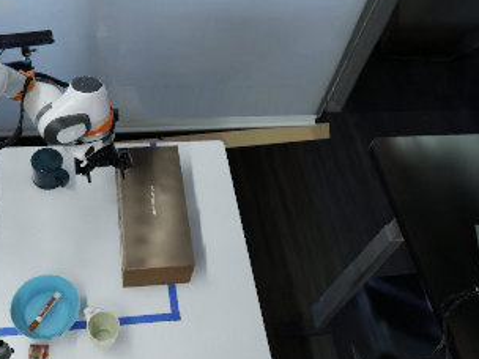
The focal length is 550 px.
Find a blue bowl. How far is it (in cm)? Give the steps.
Pixel: (52, 321)
Endpoints: (20, 331), (70, 281)
Apparent size = sqrt((70 - 20)^2 + (331 - 281)^2) = 71 px
Physical size ≈ 17.6 cm
Depth = focal length * physical size / apparent size = 550 * 17.6 / 71 = 136.3 cm
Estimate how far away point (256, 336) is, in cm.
154.3
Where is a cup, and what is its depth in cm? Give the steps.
Pixel: (106, 331)
Endpoints: (100, 308), (107, 347)
Apparent size = sqrt((107 - 100)^2 + (347 - 308)^2) = 40 px
Physical size ≈ 9.8 cm
Depth = focal length * physical size / apparent size = 550 * 9.8 / 40 = 134.8 cm
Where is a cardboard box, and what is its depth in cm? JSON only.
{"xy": [167, 255], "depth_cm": 150.5}
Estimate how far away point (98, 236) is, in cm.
164.4
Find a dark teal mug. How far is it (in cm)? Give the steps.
Pixel: (52, 159)
Endpoints: (44, 148), (53, 188)
Apparent size = sqrt((53 - 44)^2 + (188 - 148)^2) = 41 px
Physical size ≈ 12.9 cm
Depth = focal length * physical size / apparent size = 550 * 12.9 / 41 = 173.0 cm
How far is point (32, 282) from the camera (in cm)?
147.2
